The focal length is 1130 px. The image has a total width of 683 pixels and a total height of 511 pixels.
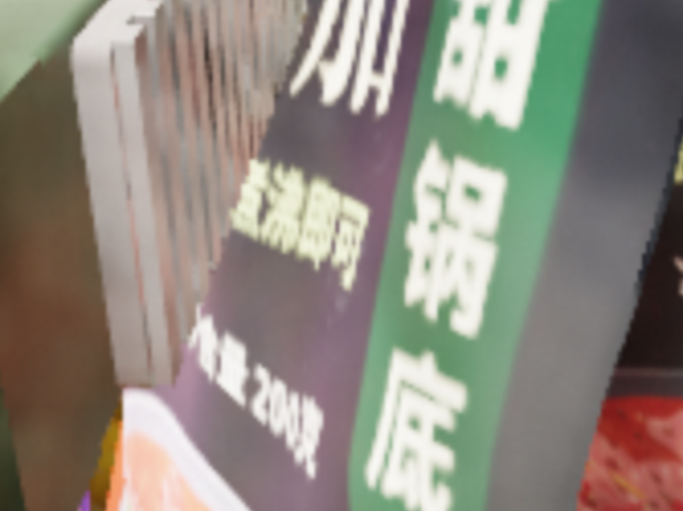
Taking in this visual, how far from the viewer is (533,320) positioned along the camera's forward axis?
0.093 m

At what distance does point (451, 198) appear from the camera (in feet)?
0.332

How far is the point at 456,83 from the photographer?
0.101m

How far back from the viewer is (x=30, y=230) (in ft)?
0.172

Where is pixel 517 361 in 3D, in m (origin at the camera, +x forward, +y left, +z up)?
(0.094, -0.015, -0.009)

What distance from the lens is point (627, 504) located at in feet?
0.725

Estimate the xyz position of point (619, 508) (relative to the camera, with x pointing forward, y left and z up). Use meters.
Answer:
(0.224, -0.054, -0.049)

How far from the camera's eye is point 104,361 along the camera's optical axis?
65 mm

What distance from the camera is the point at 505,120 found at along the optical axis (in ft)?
0.310

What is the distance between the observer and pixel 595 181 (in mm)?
88

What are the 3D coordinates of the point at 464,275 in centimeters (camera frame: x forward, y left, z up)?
(9.9, -1.1, -0.2)

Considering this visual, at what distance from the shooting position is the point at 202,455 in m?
0.154

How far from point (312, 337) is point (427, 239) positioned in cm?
2.8
